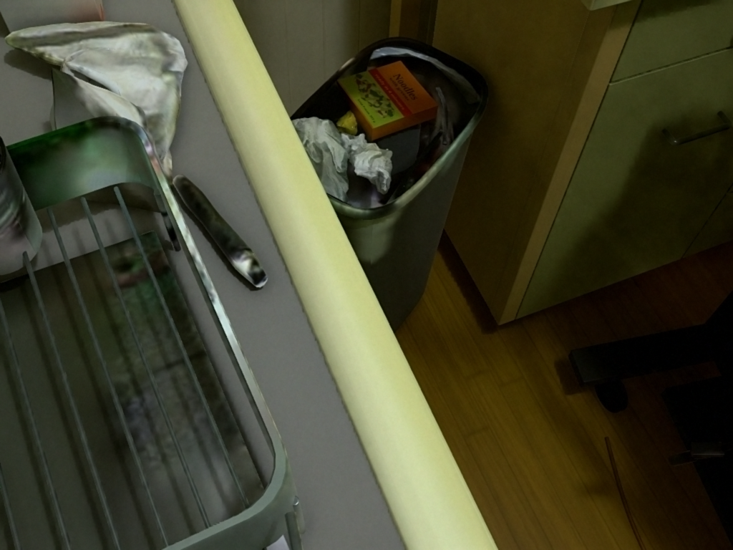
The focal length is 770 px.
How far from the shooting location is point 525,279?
1.38 m

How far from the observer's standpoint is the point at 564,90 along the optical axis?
3.337 feet

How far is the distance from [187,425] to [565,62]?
0.71 meters

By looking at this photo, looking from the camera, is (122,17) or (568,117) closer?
(122,17)

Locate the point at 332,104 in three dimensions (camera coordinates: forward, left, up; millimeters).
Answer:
(1195, 53, 266)

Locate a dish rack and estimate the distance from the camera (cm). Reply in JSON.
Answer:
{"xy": [56, 164], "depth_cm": 54.3}

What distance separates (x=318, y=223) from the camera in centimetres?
62.1

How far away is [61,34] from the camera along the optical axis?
706 millimetres

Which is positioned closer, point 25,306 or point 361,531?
point 361,531

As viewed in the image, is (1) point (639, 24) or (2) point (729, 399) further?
(2) point (729, 399)

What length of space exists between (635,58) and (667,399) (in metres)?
0.69

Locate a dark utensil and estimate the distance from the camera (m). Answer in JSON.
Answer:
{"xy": [216, 224], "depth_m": 0.607}

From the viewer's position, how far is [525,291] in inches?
56.25

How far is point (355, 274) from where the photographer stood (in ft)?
1.96

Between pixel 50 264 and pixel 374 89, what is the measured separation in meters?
0.71

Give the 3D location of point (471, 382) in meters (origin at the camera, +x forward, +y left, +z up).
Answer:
(1.552, -0.213, -0.219)

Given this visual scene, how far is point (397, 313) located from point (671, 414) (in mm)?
535

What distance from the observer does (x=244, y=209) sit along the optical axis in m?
0.64

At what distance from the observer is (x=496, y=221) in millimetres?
1362
